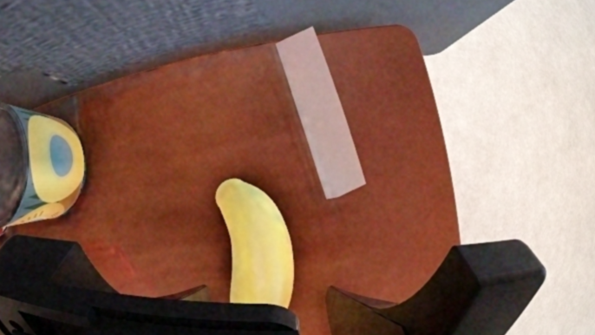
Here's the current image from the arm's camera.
- Determine the lateral and vertical displacement of the end effector required to align it with the can located at (40, 173) in the gripper's own frame. No need to be exact. Spell it out.
- Left eleven centimetres, then up seven centimetres
- In the image from the wrist camera, what shift lines the gripper up on the point at (260, 233)? No need to be exact. Spell it out.
- Left zero centimetres, then up three centimetres
- Would the gripper still be short of the point at (260, 233) after advancing 2 centimetres in the direction it points? Return a boolean.
- False
